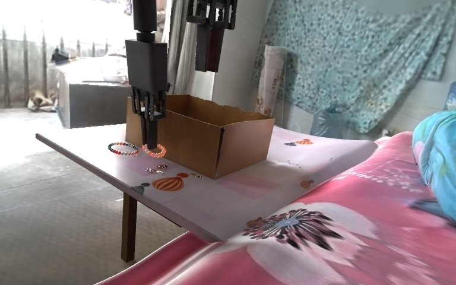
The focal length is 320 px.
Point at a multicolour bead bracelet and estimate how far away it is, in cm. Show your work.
Pixel: (114, 143)
Edges: (107, 147), (139, 150)
Span in pixels = sqrt((139 - 107)^2 + (150 - 147)^2) = 32 px
Physical span ≈ 7.4 cm
Depth = focal length * physical span / span in pixels = 320 * 7.4 / 32 = 74.0 cm
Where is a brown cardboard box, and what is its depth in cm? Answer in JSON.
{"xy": [193, 123], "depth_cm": 66.8}
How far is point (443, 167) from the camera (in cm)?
60.3
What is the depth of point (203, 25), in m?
0.52
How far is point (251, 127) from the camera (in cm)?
72.9
